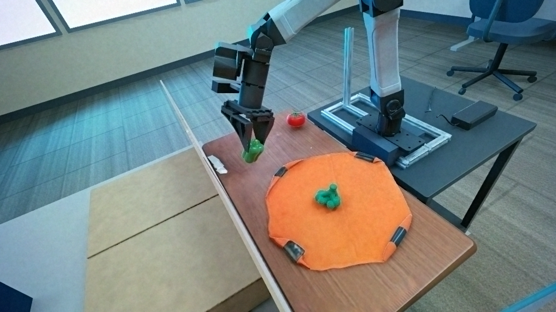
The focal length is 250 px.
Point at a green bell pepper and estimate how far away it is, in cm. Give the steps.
Pixel: (259, 149)
Endpoints: (245, 161), (260, 142)
Size in pixels = √((260 - 245)² + (161 - 142)²) = 24 px
True size ≈ 6.0 cm
Distance = focal length × true size / size in pixels = 250 × 6.0 / 24 = 62.5 cm
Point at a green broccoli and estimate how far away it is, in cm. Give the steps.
Pixel: (329, 194)
Endpoints: (318, 203), (338, 193)
Size in pixels = √((338 - 318)² + (203 - 193)²) = 22 px
True size ≈ 4.9 cm
Distance = focal length × true size / size in pixels = 250 × 4.9 / 22 = 55.7 cm
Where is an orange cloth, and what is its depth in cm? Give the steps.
Pixel: (361, 216)
Endpoints: (268, 220), (405, 201)
Size in pixels = √((405 - 268)² + (220 - 201)²) = 138 px
True size ≈ 29.9 cm
Distance = focal length × true size / size in pixels = 250 × 29.9 / 138 = 54.2 cm
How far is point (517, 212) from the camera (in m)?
1.299
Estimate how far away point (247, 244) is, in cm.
34.2
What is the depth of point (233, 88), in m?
0.628
